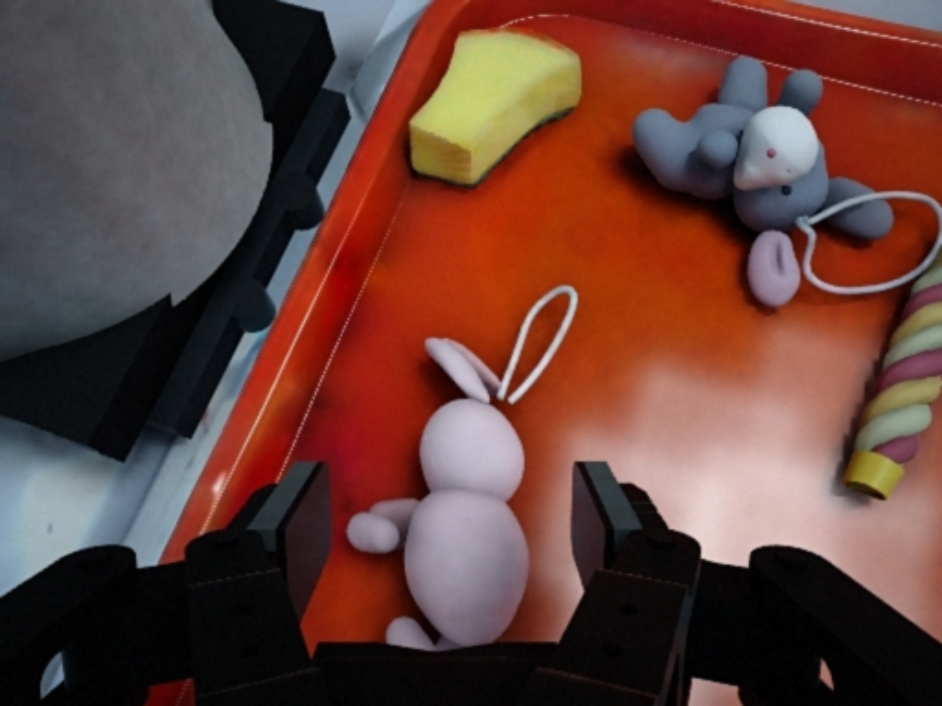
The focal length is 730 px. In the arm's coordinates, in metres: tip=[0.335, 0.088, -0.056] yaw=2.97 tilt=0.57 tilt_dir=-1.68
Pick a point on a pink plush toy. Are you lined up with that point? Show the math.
Pink plush toy: pixel (479, 445)
Going straight down, the gripper lands at: (459, 529)
Error right in the image ≈ 0.005 m
Error up in the image ≈ 0.023 m
Image right, in the arm's axes = (cos(yaw), sin(yaw)) = (cos(2.97), sin(2.97)) = (-0.985, 0.171)
Image up, in the arm's axes = (-sin(yaw), cos(yaw)) = (-0.171, -0.985)
Move = error right × image right + error up × image up = 0.005 × (-0.985, 0.171) + 0.023 × (-0.171, -0.985) = (-0.009, -0.022) m
Target = tip + move = (0.335, 0.088) + (-0.009, -0.022) = (0.326, 0.066) m
Length of the move = √((-0.009)² + (-0.022)²) = 0.024 m
Lined up (within 0.02 m)? 0.024 ≥ 0.02, so no
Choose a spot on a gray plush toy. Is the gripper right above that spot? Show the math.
Gray plush toy: pixel (781, 162)
Going straight down, the gripper lands at: (459, 529)
Error right in the image ≈ 0.099 m
Error up in the image ≈ 0.110 m
Image right, in the arm's axes = (cos(yaw), sin(yaw)) = (cos(2.97), sin(2.97)) = (-0.985, 0.171)
Image up, in the arm's axes = (-sin(yaw), cos(yaw)) = (-0.171, -0.985)
Move = error right × image right + error up × image up = 0.099 × (-0.985, 0.171) + 0.110 × (-0.171, -0.985) = (-0.116, -0.091) m
Target = tip + move = (0.335, 0.088) + (-0.116, -0.091) = (0.219, -0.003) m
Length of the move = √((-0.116)² + (-0.091)²) = 0.147 m
Lined up (within 0.02 m)? 0.147 ≥ 0.02, so no
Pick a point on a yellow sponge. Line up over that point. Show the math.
Yellow sponge: pixel (516, 85)
Going straight down, the gripper lands at: (459, 529)
Error right in the image ≈ 0.018 m
Error up in the image ≈ 0.154 m
Image right, in the arm's axes = (cos(yaw), sin(yaw)) = (cos(2.97), sin(2.97)) = (-0.985, 0.171)
Image up, in the arm's axes = (-sin(yaw), cos(yaw)) = (-0.171, -0.985)
Move = error right × image right + error up × image up = 0.018 × (-0.985, 0.171) + 0.154 × (-0.171, -0.985) = (-0.044, -0.149) m
Target = tip + move = (0.335, 0.088) + (-0.044, -0.149) = (0.291, -0.061) m
Length of the move = √((-0.044)² + (-0.149)²) = 0.155 m
Lined up before moving (within 0.02 m)? 0.155 ≥ 0.02, so no
